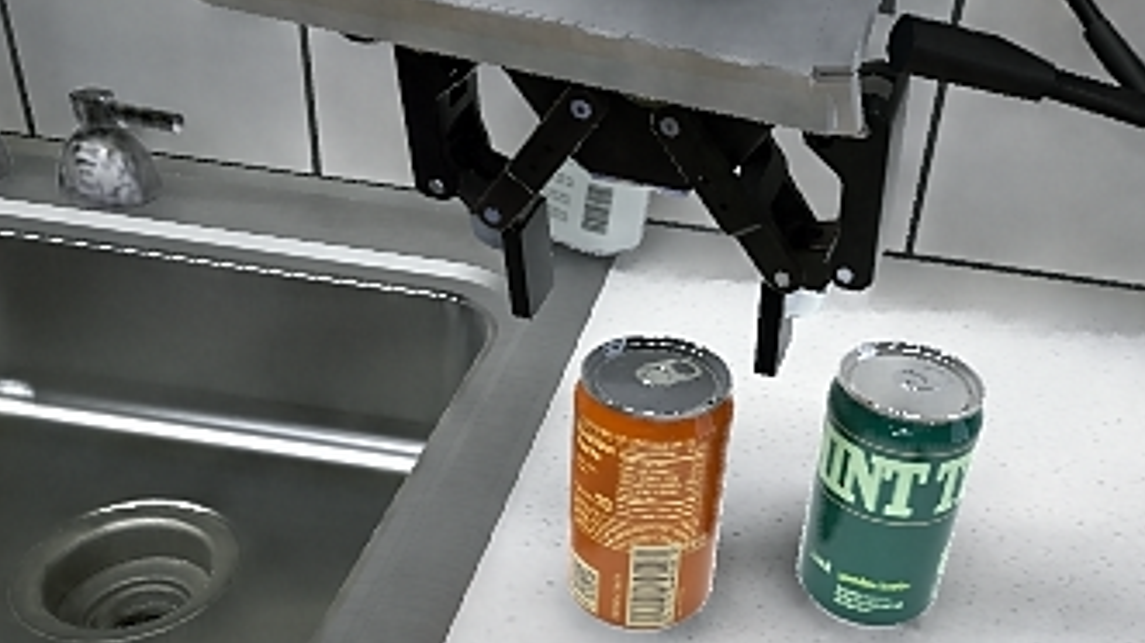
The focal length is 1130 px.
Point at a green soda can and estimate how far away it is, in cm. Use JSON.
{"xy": [887, 502], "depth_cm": 41.0}
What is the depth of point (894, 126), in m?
0.289
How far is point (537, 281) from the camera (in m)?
0.376
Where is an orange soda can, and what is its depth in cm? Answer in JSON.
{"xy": [669, 506], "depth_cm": 39.8}
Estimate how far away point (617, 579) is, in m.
0.416
